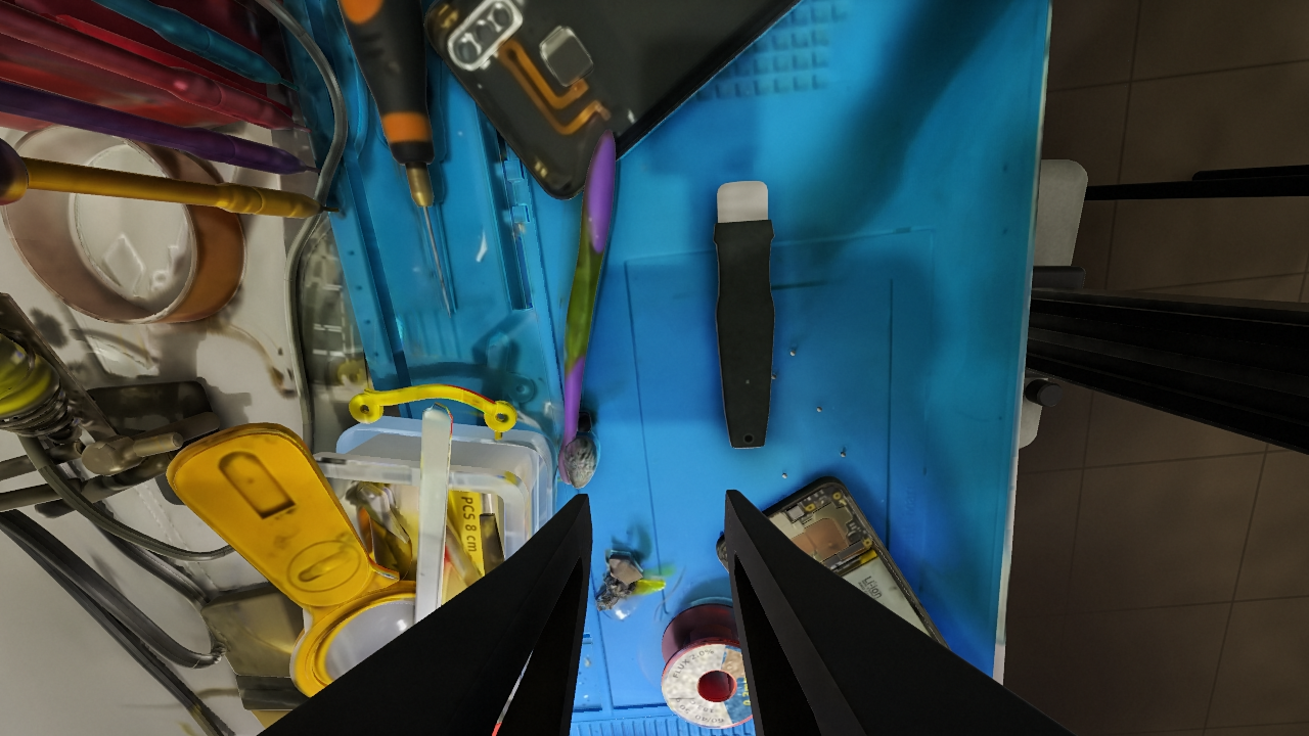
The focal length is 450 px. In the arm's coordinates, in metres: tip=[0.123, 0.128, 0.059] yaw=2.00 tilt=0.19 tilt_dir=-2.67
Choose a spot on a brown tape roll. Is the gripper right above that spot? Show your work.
Brown tape roll: at (217, 237)
Where the gripper would land: (659, 390)
Error right in the picture ≈ -0.190 m
Error up in the picture ≈ 0.077 m
Picture right, in the arm's axes = (cos(yaw), sin(yaw)) = (cos(2.00), sin(2.00)) = (-0.416, 0.909)
Picture up, in the arm's axes = (-sin(yaw), cos(yaw)) = (-0.909, -0.416)
Move = error right * picture right + error up * picture up = -0.190 * (-0.416, 0.909) + 0.077 * (-0.909, -0.416) = (0.009, -0.205) m
New position = tip + move = (0.123, 0.128) + (0.009, -0.205) = (0.132, -0.077) m
Distance to move = sqrt(0.009^2 + (-0.205)^2) = 0.205 m
Lined up (within 0.02 m)? 0.205 >= 0.02, so no
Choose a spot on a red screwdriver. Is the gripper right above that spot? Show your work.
Red screwdriver: at (222, 99)
Where the gripper would land: (659, 390)
Error right in the picture ≈ -0.138 m
Error up in the picture ≈ 0.117 m
Picture right, in the arm's axes = (cos(yaw), sin(yaw)) = (cos(2.00), sin(2.00)) = (-0.416, 0.909)
Picture up, in the arm's axes = (-sin(yaw), cos(yaw)) = (-0.909, -0.416)
Move = error right * picture right + error up * picture up = -0.138 * (-0.416, 0.909) + 0.117 * (-0.909, -0.416) = (-0.049, -0.174) m
New position = tip + move = (0.123, 0.128) + (-0.049, -0.174) = (0.074, -0.046) m
Distance to move = sqrt((-0.049)^2 + (-0.174)^2) = 0.181 m
Lined up (within 0.02 m)? 0.181 >= 0.02, so no
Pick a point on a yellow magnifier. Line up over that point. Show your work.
Yellow magnifier: at (331, 578)
Where the gripper would land: (659, 390)
Error right in the picture ≈ -0.135 m
Error up in the picture ≈ -0.060 m
Picture right, in the arm's axes = (cos(yaw), sin(yaw)) = (cos(2.00), sin(2.00)) = (-0.416, 0.909)
Picture up, in the arm's axes = (-sin(yaw), cos(yaw)) = (-0.909, -0.416)
Move = error right * picture right + error up * picture up = -0.135 * (-0.416, 0.909) + (-0.060) * (-0.909, -0.416) = (0.111, -0.098) m
New position = tip + move = (0.123, 0.128) + (0.111, -0.098) = (0.234, 0.030) m
Distance to move = sqrt(0.111^2 + (-0.098)^2) = 0.148 m
Lined up already (within 0.02 m)? 0.148 >= 0.02, so no
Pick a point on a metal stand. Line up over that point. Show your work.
Metal stand: at (140, 419)
Where the gripper would land: (659, 390)
Error right in the picture ≈ -0.252 m
Error up in the picture ≈ -0.006 m
Picture right, in the arm's axes = (cos(yaw), sin(yaw)) = (cos(2.00), sin(2.00)) = (-0.416, 0.909)
Picture up, in the arm's axes = (-sin(yaw), cos(yaw)) = (-0.909, -0.416)
Move = error right * picture right + error up * picture up = -0.252 * (-0.416, 0.909) + (-0.006) * (-0.909, -0.416) = (0.110, -0.227) m
New position = tip + move = (0.123, 0.128) + (0.110, -0.227) = (0.233, -0.099) m
Distance to move = sqrt(0.110^2 + (-0.227)^2) = 0.252 m
Lined up already (within 0.02 m)? 0.252 >= 0.02, so no
